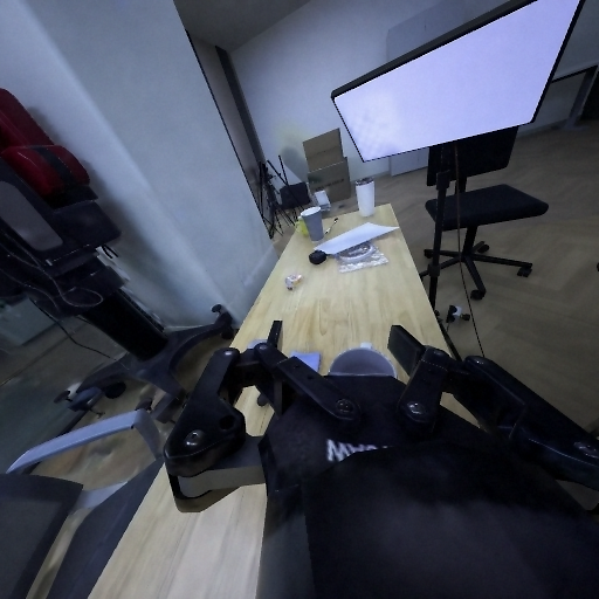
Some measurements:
Seen from the wrist camera, the spot at pixel 160,529 sits off the gripper axis vertically, at thirty-four centimetres down.
Compared with the fingertips, the spot at pixel 293,328 sits off to the side by five centimetres to the left.
From the current fingertip position, the spot at pixel 337,342 is reached by moving six centimetres to the right, sixteen centimetres down and twenty-five centimetres forward.
In the gripper frame, the vertical correction needed to align with the spot at pixel 293,328 is seventeen centimetres down.
Counting only the direction the gripper points, the spot at pixel 293,328 is ahead of the jaw tips by thirty-three centimetres.
To grasp the spot at pixel 160,529, the jaws have to slide left.
